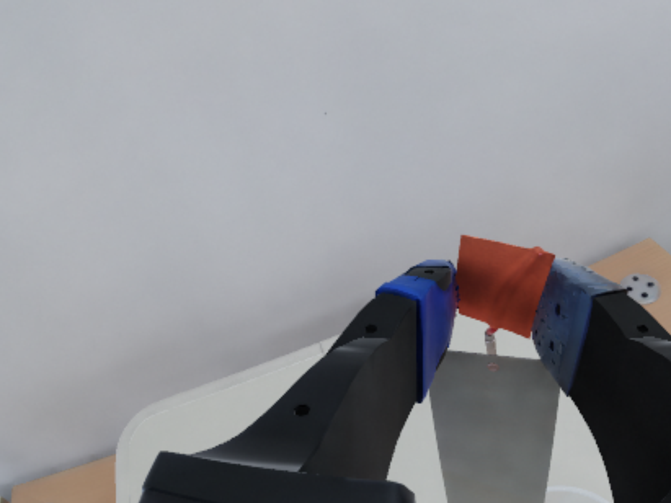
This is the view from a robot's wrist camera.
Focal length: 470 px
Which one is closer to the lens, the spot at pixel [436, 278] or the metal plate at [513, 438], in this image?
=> The spot at pixel [436, 278] is closer.
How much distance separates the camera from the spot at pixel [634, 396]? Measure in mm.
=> Maybe 66 millimeters.
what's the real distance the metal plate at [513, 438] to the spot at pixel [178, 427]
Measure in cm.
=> approx 42.4 centimeters
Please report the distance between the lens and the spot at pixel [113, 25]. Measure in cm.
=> I'd estimate 42.2 centimeters.
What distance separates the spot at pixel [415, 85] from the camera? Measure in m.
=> Around 0.539 meters.
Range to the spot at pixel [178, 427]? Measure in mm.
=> About 476 millimeters.
